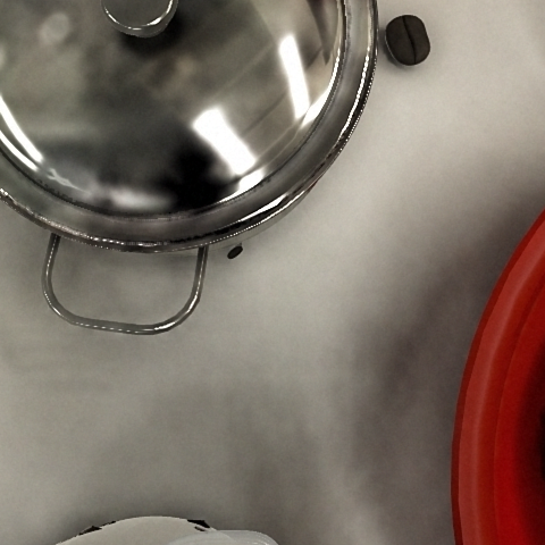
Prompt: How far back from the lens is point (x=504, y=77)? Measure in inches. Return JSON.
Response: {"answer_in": 8.3}

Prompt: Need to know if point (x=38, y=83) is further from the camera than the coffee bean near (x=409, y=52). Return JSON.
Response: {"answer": false}

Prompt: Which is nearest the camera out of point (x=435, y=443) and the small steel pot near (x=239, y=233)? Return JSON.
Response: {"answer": "small steel pot near (x=239, y=233)"}

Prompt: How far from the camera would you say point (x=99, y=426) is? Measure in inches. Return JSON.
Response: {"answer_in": 8.0}

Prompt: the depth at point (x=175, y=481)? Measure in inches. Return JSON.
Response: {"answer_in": 7.9}

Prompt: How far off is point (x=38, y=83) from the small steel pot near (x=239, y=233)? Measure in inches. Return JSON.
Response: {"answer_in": 2.1}

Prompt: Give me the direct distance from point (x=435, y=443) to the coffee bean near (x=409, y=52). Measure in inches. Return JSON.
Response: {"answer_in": 4.0}

